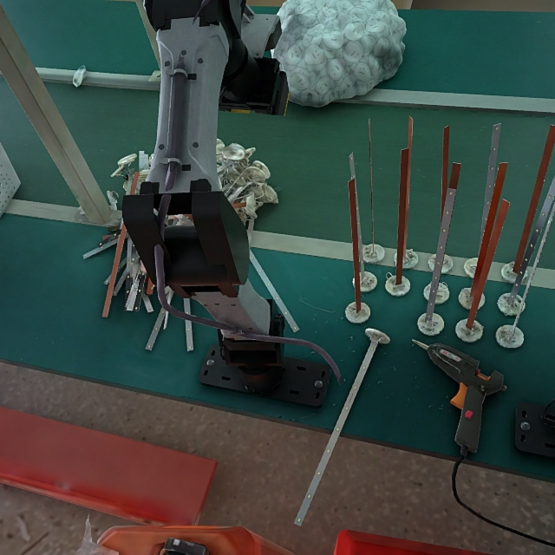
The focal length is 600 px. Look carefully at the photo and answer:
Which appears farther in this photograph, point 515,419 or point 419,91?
point 419,91

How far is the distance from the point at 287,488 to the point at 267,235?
0.771 metres

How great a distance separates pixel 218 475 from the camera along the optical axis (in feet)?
5.219

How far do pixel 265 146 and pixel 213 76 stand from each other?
676 mm

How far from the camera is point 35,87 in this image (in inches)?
36.46

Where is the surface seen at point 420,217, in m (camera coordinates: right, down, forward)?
(0.257, -0.109, 1.076)

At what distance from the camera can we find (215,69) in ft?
1.889

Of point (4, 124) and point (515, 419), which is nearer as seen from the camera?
point (515, 419)

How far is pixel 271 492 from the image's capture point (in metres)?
1.546

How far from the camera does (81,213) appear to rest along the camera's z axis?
1.186 meters

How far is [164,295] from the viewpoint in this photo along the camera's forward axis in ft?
1.974

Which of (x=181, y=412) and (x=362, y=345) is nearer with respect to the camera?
(x=362, y=345)

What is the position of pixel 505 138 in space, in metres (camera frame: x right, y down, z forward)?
(0.441, -0.270, 1.157)

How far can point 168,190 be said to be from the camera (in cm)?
52.8

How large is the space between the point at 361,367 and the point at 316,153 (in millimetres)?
498

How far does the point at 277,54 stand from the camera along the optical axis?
1.243 metres

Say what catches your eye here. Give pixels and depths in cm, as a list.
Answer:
- led strip (304, 506): 81.9 cm
- black cable (516, 532): 95.8 cm
- black hot glue gun (457, 363): 86.5 cm

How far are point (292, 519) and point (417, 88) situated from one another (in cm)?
106.8
